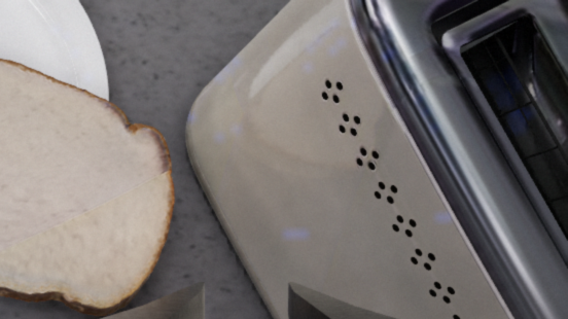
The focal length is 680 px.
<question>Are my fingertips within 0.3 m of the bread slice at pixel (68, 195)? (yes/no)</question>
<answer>Yes</answer>
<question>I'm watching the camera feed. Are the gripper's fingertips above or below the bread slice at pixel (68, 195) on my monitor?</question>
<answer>Below</answer>
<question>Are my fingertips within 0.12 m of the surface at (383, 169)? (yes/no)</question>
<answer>Yes</answer>
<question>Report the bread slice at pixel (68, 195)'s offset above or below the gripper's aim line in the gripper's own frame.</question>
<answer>0.011 m down</answer>
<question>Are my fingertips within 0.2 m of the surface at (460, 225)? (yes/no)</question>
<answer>Yes</answer>
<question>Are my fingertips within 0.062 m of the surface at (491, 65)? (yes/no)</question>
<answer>No</answer>
